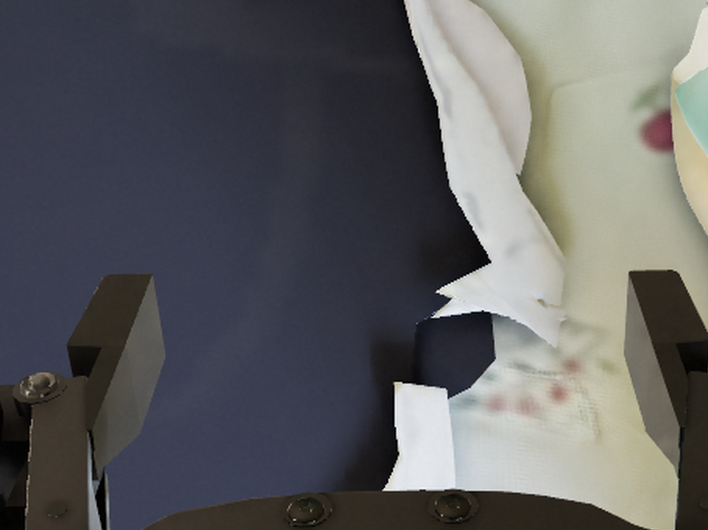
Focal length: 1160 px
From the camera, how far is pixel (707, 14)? roughly 0.315 meters
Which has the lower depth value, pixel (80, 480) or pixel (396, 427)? pixel (80, 480)
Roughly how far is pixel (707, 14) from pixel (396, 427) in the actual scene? roughly 0.154 meters
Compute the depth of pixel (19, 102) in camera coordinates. roughly 0.392 meters
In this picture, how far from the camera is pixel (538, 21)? roughly 0.396 meters
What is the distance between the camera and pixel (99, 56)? roughly 0.394 meters
